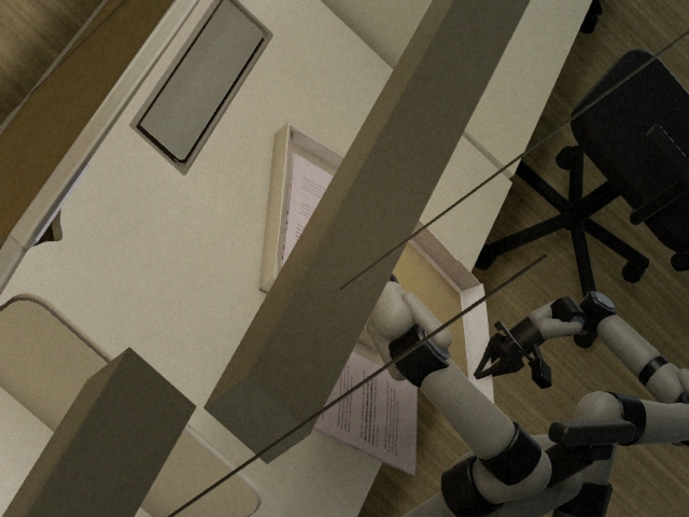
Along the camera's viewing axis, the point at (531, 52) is 5.69 meters out.
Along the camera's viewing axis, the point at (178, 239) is 4.66 meters out.
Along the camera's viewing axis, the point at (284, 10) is 5.19 meters out.
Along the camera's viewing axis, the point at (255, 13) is 5.12 meters out.
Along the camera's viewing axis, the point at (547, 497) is 4.21 meters out.
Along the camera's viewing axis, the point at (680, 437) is 4.44 meters out.
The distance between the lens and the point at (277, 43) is 5.12 meters.
